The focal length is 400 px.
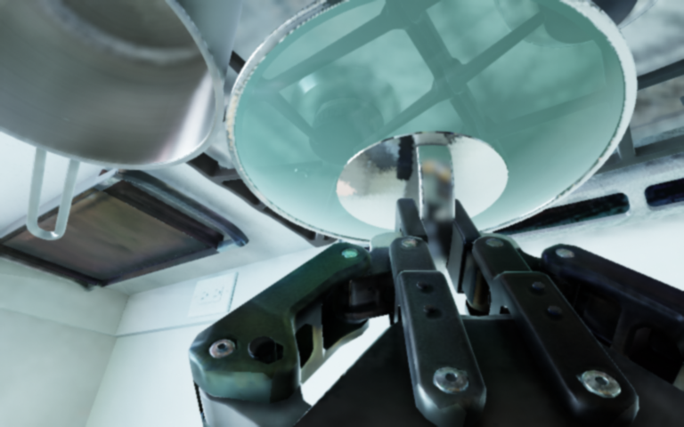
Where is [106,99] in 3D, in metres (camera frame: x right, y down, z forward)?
(-0.170, -0.083, 0.292)

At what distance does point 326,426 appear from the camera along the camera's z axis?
70mm

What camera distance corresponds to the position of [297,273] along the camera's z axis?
4.31 inches

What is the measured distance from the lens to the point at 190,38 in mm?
300

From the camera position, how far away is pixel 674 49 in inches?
14.33

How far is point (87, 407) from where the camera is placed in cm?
89.9

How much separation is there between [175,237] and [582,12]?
63.9 cm

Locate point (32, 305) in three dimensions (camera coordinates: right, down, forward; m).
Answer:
(-0.648, 0.193, 0.847)

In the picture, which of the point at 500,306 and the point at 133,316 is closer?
the point at 500,306

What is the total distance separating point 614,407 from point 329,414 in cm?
4.7

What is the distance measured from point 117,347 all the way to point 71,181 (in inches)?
32.09

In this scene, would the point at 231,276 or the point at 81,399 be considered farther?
the point at 81,399

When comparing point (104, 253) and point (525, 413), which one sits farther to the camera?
point (104, 253)

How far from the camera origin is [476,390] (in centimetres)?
6.8

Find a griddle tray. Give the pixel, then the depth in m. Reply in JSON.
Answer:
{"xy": [106, 249], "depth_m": 0.721}

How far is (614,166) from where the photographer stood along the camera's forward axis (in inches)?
15.32

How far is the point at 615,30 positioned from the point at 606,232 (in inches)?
15.50

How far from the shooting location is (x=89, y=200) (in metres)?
0.575
